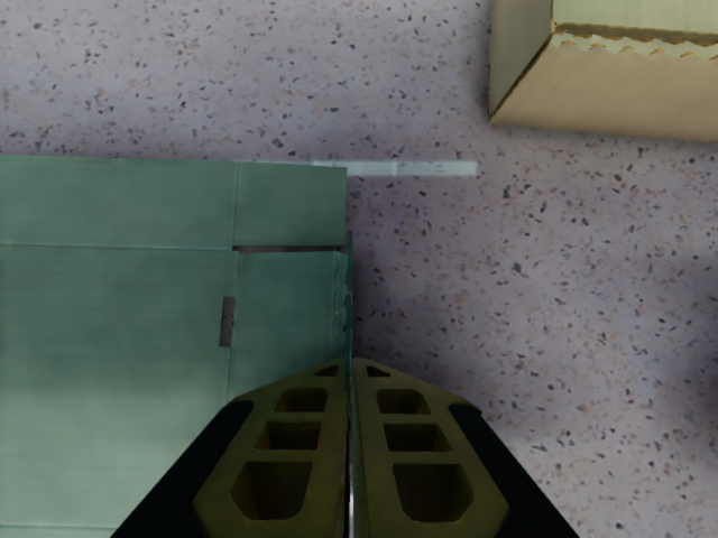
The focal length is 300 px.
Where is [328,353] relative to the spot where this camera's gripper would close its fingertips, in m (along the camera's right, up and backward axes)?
(-0.008, 0.003, -0.010)

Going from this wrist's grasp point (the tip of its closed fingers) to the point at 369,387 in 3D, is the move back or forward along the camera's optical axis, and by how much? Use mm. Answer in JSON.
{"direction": "back", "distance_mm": 24}

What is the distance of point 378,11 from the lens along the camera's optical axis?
0.444 ft

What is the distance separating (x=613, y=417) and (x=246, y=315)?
0.475 ft

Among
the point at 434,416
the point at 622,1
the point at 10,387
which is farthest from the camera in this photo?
the point at 10,387

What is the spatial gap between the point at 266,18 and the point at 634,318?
20.1 centimetres

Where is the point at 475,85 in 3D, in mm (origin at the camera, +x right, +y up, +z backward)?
(51, 80, -131)

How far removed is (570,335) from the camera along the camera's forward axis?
11.8cm

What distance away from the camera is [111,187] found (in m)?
0.122

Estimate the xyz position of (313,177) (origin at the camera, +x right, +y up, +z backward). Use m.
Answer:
(-0.019, 0.037, -0.123)

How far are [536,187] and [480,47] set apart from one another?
68 millimetres

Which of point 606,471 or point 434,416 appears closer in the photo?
point 434,416

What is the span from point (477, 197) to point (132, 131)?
14.8 centimetres

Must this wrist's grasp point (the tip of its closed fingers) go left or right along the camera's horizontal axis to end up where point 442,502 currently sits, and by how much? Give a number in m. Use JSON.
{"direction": "right", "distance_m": 0.017}

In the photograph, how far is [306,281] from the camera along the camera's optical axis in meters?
0.111

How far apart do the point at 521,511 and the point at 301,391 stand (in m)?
0.047

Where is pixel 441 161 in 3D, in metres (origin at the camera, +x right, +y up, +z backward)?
(0.035, 0.045, -0.127)

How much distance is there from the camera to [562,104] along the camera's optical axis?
112 millimetres

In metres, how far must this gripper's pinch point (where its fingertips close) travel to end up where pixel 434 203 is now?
0.074

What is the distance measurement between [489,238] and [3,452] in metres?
0.198

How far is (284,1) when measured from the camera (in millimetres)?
136

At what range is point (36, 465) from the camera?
108mm

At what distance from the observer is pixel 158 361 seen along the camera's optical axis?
0.113 metres

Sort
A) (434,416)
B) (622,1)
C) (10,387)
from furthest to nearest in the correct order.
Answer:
(10,387) > (622,1) > (434,416)

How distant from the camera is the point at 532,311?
0.119m

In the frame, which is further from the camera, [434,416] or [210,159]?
[210,159]
